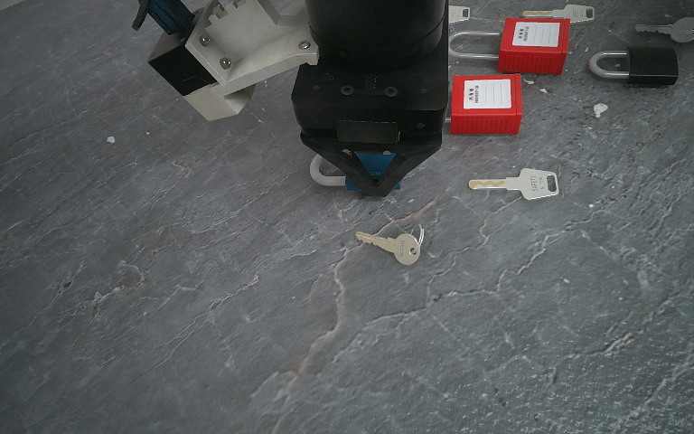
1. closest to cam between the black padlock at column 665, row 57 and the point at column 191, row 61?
The point at column 191, row 61
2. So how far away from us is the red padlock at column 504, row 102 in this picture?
About 280mm
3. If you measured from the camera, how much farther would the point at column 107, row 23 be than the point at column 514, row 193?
About 205mm
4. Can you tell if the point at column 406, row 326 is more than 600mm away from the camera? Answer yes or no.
No
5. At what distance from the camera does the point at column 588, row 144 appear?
About 276mm
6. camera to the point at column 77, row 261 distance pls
About 305mm
